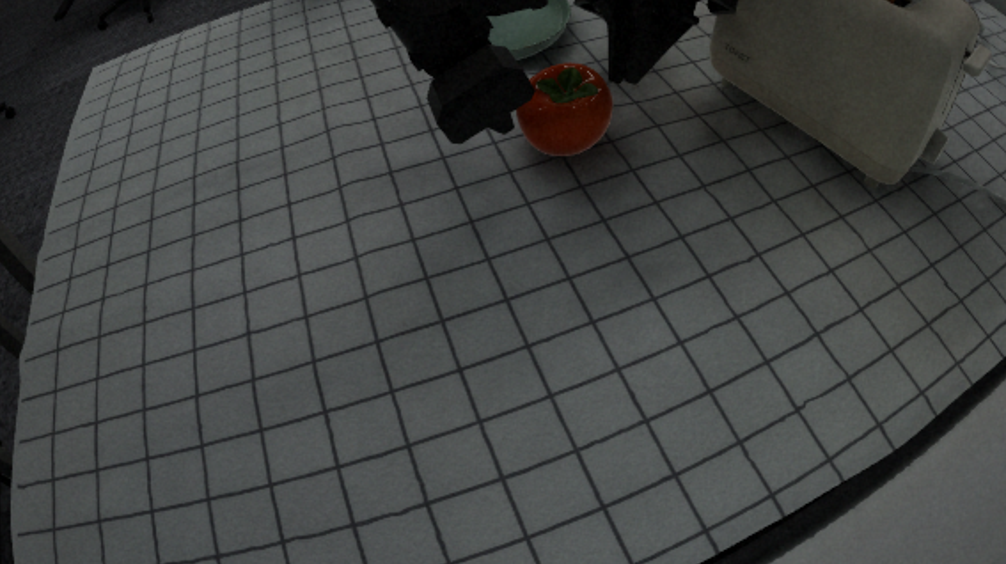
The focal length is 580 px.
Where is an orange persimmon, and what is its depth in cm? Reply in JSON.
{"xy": [568, 107], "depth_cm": 44.5}
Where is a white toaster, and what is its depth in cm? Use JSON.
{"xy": [808, 61], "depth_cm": 43.0}
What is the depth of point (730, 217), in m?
0.438
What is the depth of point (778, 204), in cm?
44.5
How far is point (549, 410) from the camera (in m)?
0.343
